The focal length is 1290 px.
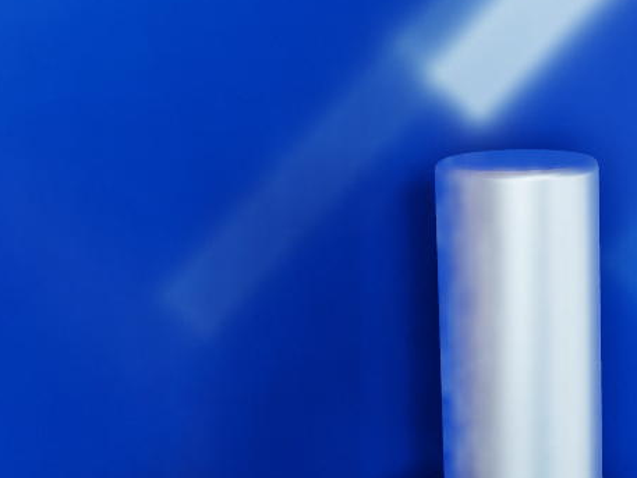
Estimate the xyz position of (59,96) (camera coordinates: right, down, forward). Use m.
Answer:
(-0.023, -0.013, 0.119)

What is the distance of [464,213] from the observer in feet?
0.311

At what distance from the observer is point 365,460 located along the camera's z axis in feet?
0.402

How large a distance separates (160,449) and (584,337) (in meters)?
0.047

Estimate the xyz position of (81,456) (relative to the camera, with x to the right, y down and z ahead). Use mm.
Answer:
(-22, 20, 126)

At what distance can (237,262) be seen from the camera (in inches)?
4.74

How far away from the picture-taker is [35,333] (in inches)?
4.89

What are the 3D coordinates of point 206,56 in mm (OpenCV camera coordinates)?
(-10, -16, 117)

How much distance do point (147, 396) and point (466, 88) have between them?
0.042 m

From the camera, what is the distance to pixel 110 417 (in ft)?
0.410

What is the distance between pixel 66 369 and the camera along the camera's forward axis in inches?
4.91

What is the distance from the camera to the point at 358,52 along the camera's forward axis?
0.115m

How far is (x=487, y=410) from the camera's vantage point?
0.318 ft

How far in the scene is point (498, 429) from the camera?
3.81 inches
